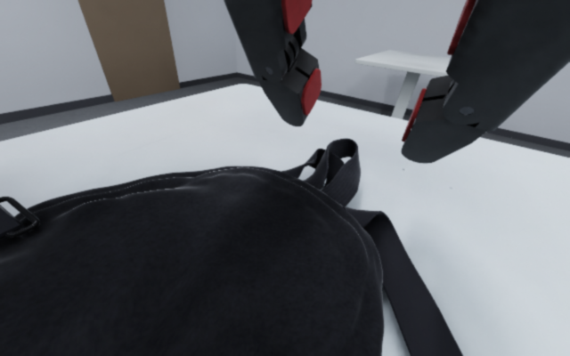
The depth gap between the spot at [129, 272] and the farther spot at [413, 306] is 4 centimetres.
Of the spot at [115, 273] and the spot at [327, 189], the camera is farther from the spot at [327, 189].
Taking depth into account, the spot at [129, 272] and the spot at [327, 189] are 15 centimetres apart.
The segment joining the spot at [69, 314] and the spot at [115, 273] has a length of 2 centimetres.
Measured point to point, the spot at [156, 288] and the spot at [413, 306] are 15 centimetres apart.
